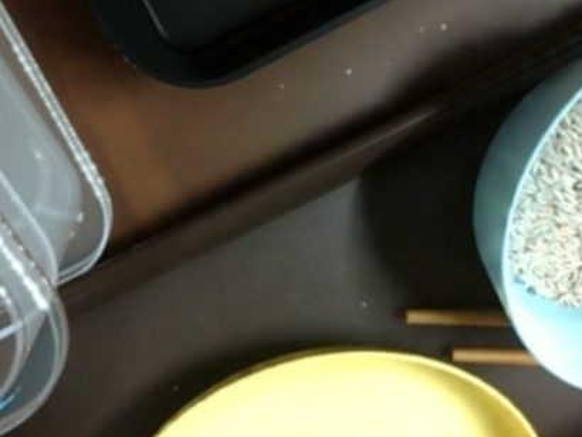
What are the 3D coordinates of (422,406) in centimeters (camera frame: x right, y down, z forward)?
(5.4, 7.7, 23.8)

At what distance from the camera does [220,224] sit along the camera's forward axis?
0.193 metres

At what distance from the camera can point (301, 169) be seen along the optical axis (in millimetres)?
191

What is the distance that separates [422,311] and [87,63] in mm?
146

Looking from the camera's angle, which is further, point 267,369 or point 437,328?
point 437,328

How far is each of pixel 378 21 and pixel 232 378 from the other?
0.430 feet

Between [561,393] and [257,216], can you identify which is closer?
[257,216]

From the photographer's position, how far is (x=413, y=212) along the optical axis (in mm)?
216

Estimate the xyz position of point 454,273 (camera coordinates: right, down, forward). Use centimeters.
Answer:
(6.3, 2.1, 22.6)

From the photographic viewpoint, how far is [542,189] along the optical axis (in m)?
0.207

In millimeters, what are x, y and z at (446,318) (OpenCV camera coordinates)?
(59, 38, 224)

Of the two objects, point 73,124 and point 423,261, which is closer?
point 73,124

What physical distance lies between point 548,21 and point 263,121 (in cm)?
10.4

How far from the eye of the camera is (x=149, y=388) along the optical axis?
0.221 metres

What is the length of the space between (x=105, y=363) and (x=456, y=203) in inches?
5.60

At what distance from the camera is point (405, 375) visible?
23.2 cm

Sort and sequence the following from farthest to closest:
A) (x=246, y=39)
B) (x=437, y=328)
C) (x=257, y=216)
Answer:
(x=437, y=328) → (x=257, y=216) → (x=246, y=39)

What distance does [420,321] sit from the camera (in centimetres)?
22.3

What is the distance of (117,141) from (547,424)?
0.699 ft

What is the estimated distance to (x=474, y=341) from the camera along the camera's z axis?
236 mm

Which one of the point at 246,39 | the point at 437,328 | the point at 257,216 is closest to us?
the point at 246,39

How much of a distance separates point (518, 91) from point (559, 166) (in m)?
0.030

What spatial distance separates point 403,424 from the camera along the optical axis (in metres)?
0.239
